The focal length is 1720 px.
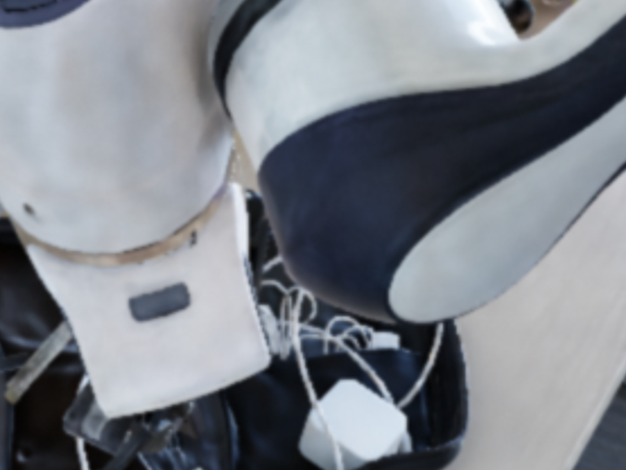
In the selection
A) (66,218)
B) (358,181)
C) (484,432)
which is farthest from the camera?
(484,432)

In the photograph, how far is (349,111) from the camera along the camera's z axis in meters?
0.515

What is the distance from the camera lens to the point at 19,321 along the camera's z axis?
3.206 feet

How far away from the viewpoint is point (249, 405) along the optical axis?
3.148 feet

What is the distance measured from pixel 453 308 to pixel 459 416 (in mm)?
420

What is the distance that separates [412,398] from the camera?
3.189ft

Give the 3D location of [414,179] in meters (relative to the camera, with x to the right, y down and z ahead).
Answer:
(0.030, -0.016, 0.504)

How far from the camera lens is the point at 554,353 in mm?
1020

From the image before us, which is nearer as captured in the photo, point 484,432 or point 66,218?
point 66,218

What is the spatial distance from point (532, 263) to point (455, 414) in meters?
0.425

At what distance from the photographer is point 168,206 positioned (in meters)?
0.602

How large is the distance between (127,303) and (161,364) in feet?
0.083

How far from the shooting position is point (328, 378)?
3.186 ft

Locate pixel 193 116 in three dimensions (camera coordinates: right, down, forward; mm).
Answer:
(-39, -39, 574)

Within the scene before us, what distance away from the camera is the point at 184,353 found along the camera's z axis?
61.4 cm

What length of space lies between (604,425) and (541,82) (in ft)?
4.871

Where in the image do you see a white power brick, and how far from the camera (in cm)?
(380, 432), 92.5 cm

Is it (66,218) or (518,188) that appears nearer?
(518,188)
